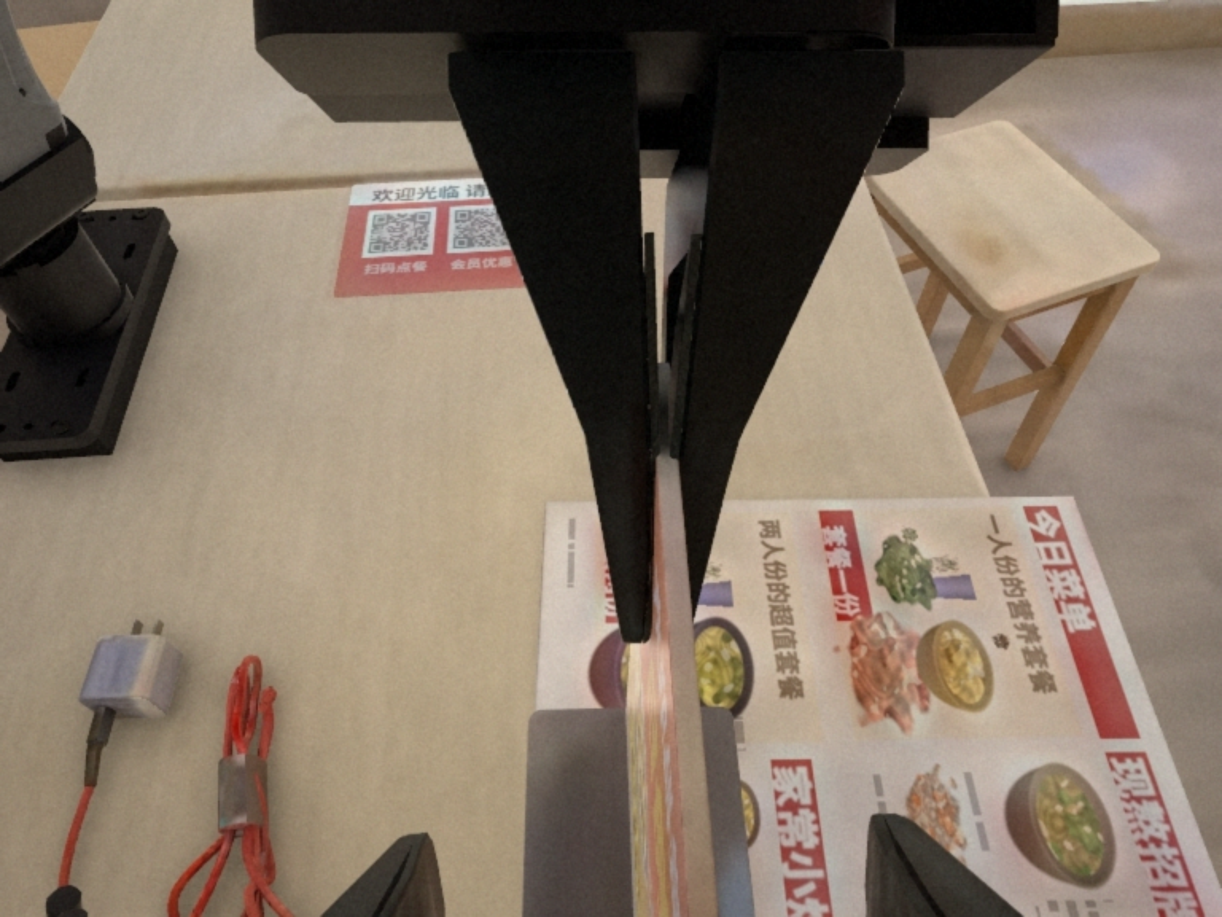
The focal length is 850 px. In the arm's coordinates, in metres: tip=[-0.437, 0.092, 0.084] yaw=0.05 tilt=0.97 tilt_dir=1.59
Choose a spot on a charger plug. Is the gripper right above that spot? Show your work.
Charger plug: pixel (132, 666)
Going straight down, the gripper lands: below the image
Gap right in the image ≈ -0.226 m
Gap up in the image ≈ 0.143 m
Image right, in the arm's axes = (cos(yaw), sin(yaw)) = (cos(0.05), sin(0.05)) = (0.999, 0.050)
Image up, in the arm's axes = (-sin(yaw), cos(yaw)) = (-0.050, 0.999)
Move = gap right × image right + gap up × image up = -0.226 × (0.999, 0.050) + 0.143 × (-0.050, 0.999) = (-0.233, 0.132) m
New position = tip + move = (-0.437, 0.092) + (-0.233, 0.132) = (-0.670, 0.224) m
Length of the move = √((-0.233)² + 0.132²) = 0.268 m
Lined up (within 0.02 m)? 0.268 ≥ 0.02, so no
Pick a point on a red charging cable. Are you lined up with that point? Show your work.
Red charging cable: pixel (245, 768)
Going straight down, the gripper lands: below the image
Gap right in the image ≈ -0.165 m
Gap up in the image ≈ 0.096 m
Image right, in the arm's axes = (cos(yaw), sin(yaw)) = (cos(0.05), sin(0.05)) = (0.999, 0.050)
Image up, in the arm's axes = (-sin(yaw), cos(yaw)) = (-0.050, 0.999)
Move = gap right × image right + gap up × image up = -0.165 × (0.999, 0.050) + 0.096 × (-0.050, 0.999) = (-0.170, 0.088) m
New position = tip + move = (-0.437, 0.092) + (-0.170, 0.088) = (-0.607, 0.180) m
Length of the move = √((-0.170)² + 0.088²) = 0.191 m
Lined up (within 0.02 m)? 0.191 ≥ 0.02, so no
